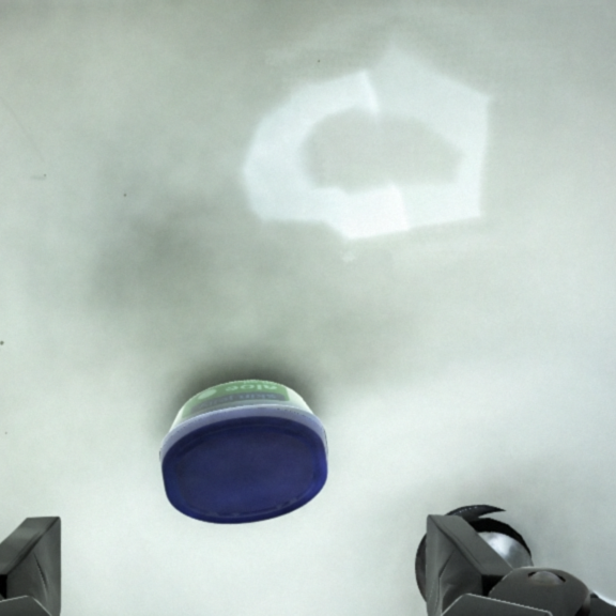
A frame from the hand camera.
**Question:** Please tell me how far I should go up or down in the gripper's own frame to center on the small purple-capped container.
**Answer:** up 1.6 cm

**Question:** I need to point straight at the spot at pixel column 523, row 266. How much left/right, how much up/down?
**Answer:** right 10.5 cm, up 6.9 cm

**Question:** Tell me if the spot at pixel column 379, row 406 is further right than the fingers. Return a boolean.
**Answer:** true

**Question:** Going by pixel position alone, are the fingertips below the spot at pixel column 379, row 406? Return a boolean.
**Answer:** true

